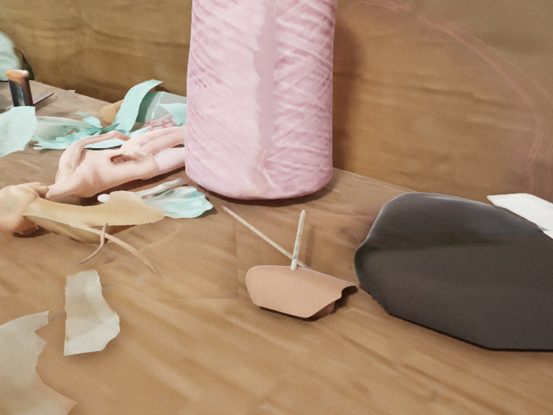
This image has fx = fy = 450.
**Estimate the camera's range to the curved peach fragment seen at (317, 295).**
231 millimeters

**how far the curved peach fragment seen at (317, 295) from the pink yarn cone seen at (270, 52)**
166 millimeters

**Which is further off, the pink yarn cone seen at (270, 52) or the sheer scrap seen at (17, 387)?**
The pink yarn cone

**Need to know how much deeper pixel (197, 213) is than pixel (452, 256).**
91 millimeters

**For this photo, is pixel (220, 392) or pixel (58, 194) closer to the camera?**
Pixel (220, 392)

